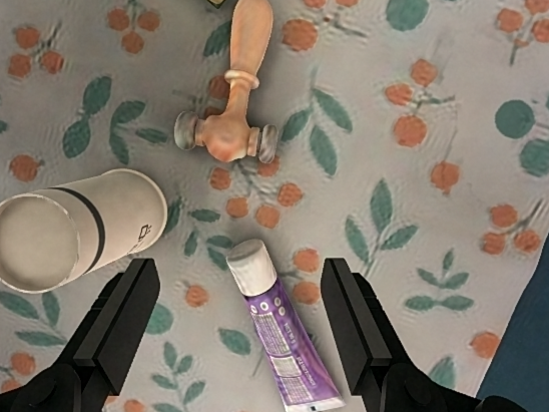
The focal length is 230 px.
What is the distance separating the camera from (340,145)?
198 millimetres

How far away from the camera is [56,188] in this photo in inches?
4.50

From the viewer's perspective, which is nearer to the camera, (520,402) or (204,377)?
(204,377)

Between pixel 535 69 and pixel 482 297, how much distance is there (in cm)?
19.6

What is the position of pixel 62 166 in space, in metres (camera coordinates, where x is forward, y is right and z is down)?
(0.178, -0.192, -0.037)

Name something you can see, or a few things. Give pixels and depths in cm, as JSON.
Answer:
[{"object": "light orange toy hammer", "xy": [248, 43], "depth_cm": 14.8}, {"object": "purple tube", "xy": [293, 379], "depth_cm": 21.2}, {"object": "white paper cup", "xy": [73, 247], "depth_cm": 11.4}]

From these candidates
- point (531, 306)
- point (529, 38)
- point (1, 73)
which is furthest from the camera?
point (531, 306)

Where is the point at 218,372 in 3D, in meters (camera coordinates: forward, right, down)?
(0.227, -0.057, 0.146)

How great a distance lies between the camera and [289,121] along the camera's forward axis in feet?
0.623

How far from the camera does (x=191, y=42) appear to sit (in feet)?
0.553

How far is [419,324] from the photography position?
0.772 feet

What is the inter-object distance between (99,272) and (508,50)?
1.307 ft

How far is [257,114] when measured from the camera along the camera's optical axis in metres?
0.186

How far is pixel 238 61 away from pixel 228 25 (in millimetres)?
50

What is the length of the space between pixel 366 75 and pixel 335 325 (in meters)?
0.189

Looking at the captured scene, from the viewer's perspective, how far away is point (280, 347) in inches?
7.66

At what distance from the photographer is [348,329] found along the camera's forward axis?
8.3 cm

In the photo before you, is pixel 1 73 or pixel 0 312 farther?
pixel 0 312
